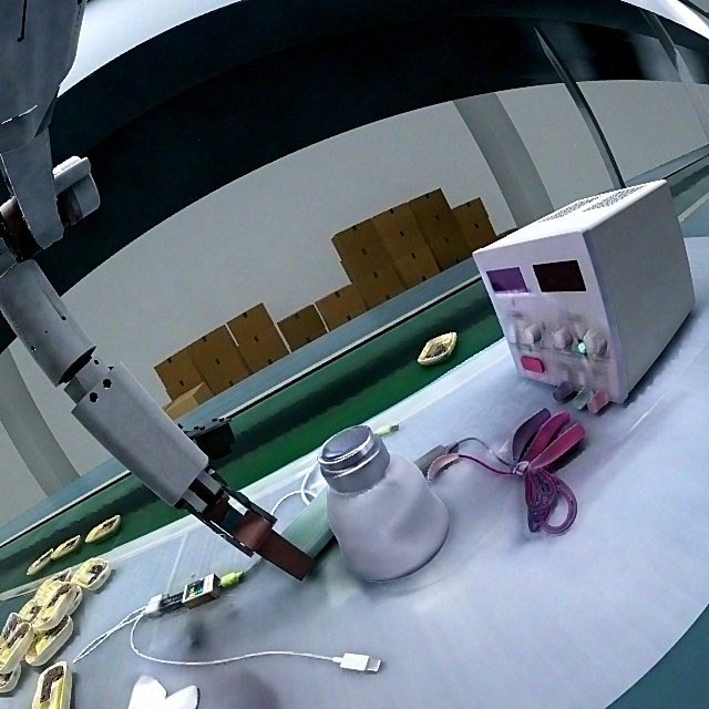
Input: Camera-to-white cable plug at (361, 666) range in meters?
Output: 0.14 m.
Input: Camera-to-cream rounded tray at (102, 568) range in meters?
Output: 0.34 m.
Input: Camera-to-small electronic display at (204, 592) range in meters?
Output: 0.25 m.
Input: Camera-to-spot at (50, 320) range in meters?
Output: 0.15 m.
